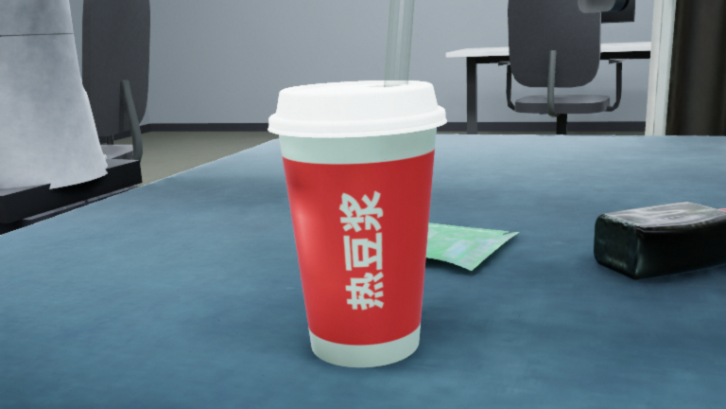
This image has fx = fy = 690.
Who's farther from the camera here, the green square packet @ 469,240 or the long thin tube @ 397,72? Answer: The green square packet is the farther one.
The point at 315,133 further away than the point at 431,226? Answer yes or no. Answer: no
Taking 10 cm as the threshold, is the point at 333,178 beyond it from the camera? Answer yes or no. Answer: yes
